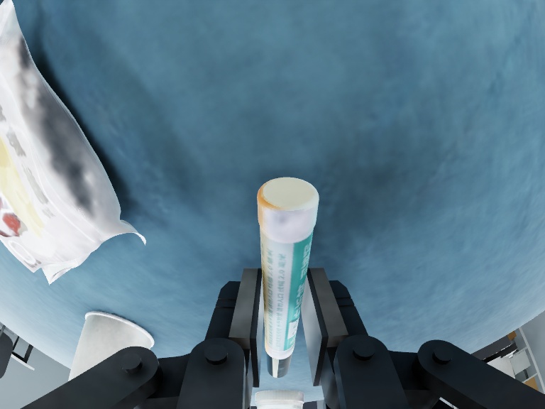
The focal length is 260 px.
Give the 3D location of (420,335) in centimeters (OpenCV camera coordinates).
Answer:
(13.2, 11.7, 18.2)

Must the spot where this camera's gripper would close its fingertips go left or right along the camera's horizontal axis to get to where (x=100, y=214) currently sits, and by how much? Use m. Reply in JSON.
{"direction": "left", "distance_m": 0.061}

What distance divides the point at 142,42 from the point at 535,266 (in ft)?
0.97

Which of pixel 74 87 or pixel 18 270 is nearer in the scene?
pixel 74 87

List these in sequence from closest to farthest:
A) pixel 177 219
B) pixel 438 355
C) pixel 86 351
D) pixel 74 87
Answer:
pixel 438 355 → pixel 74 87 → pixel 177 219 → pixel 86 351

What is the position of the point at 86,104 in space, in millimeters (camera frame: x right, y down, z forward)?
(-66, -35, 69)

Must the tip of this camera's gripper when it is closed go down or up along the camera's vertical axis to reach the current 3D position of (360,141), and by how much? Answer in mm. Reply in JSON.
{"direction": "up", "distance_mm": 54}

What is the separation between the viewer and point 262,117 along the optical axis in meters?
0.07

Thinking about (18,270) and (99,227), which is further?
(18,270)

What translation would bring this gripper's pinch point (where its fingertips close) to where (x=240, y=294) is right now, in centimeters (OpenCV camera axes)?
(-1.3, -0.7, -1.4)

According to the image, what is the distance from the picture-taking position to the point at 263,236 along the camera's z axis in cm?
6.9

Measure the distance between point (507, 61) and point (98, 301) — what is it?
0.27m

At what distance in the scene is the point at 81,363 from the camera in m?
0.12

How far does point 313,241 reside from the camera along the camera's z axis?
106mm

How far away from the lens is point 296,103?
2.84 inches

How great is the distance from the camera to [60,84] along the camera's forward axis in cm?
6.3

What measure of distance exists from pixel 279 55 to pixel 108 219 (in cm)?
7.5

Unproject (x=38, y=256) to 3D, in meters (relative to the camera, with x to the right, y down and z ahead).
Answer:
(-0.110, 0.025, 0.083)

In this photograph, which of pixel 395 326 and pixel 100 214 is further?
pixel 395 326

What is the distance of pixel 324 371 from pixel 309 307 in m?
0.02

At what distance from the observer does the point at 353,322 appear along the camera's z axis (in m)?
0.06

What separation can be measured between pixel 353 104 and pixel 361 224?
1.97 inches

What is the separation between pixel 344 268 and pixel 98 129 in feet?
0.40

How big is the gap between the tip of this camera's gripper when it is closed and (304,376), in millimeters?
221

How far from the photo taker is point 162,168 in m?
0.09

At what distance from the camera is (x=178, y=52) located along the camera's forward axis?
6.2 centimetres

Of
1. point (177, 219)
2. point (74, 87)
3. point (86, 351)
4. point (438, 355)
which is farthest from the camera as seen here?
point (86, 351)
